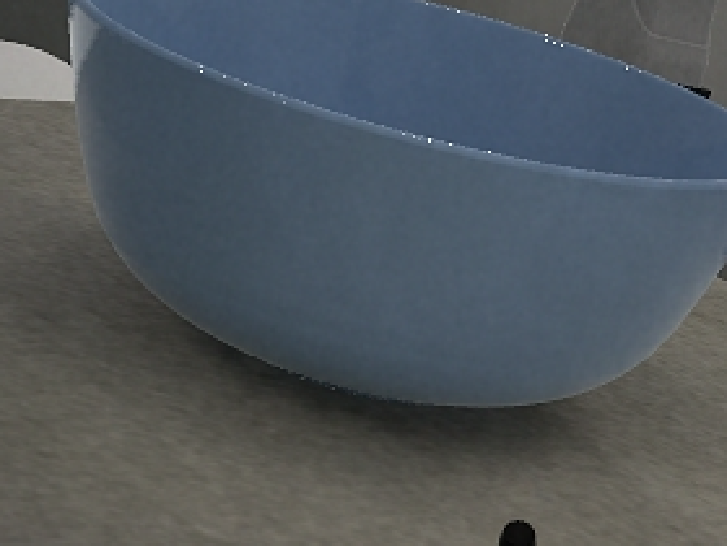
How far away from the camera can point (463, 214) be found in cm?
41.3

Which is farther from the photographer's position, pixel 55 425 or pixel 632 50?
pixel 632 50

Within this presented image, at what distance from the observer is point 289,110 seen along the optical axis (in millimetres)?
409

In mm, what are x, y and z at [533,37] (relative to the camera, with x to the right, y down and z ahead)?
(55, -77, 587)

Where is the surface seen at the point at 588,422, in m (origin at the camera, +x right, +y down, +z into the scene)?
(0.063, 0.042, 0.505)

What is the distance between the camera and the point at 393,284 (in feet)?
1.392

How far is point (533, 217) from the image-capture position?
1.362 feet

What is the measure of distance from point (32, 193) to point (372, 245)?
0.196 m

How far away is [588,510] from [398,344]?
2.52 inches

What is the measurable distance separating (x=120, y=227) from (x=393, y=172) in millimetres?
89

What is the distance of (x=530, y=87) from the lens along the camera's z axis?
587mm

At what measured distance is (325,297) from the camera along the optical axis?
1.412ft

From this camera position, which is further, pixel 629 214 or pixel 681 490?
pixel 681 490

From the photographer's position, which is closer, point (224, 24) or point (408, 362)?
point (408, 362)

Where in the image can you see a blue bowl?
[299,149]

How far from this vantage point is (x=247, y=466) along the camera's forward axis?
1.391 ft

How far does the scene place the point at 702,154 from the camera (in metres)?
0.538

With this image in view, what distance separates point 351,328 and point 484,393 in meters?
0.042
